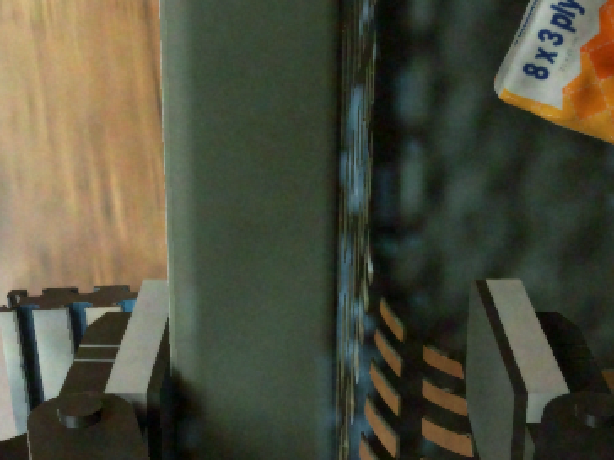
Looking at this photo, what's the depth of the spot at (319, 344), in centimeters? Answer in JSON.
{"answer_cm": 15.7}
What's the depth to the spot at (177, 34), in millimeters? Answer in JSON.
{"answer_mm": 138}
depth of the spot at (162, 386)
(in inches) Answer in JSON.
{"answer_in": 5.9}
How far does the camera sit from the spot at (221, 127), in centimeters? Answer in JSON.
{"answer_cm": 14.3}
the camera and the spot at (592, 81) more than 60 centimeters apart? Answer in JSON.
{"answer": false}
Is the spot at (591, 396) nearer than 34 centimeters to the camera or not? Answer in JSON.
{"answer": true}
